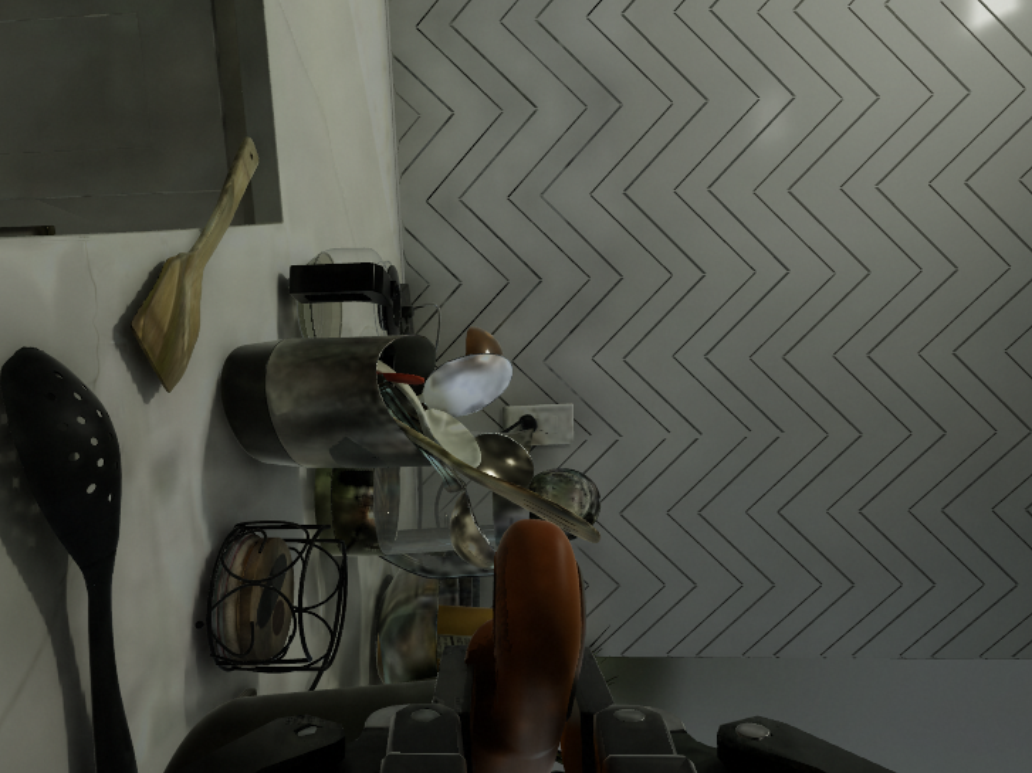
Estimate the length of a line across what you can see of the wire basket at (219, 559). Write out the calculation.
Physical size ≈ 11.8 cm
Edges: (274, 673), (279, 520)
Apparent size = sqrt((279 - 274)^2 + (673 - 520)^2) = 153 px
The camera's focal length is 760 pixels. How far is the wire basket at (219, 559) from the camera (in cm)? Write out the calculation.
Depth = focal length * physical size / apparent size = 760 * 11.8 / 153 = 58.6 cm
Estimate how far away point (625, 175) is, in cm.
135.9
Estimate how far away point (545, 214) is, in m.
1.382
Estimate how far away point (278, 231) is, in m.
0.766
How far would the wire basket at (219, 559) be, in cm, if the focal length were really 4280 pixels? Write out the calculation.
Depth = focal length * physical size / apparent size = 4280 * 11.8 / 153 = 330.1 cm
